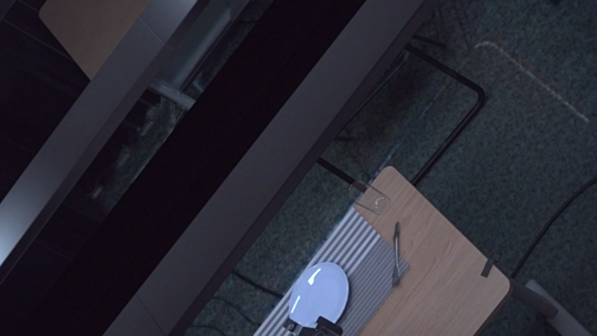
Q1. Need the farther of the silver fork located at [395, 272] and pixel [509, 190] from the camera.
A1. pixel [509, 190]

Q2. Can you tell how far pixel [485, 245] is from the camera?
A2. ~5.02 m

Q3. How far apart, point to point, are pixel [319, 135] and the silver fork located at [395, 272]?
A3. ~1.88 m

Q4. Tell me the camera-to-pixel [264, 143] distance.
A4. ~2.46 m

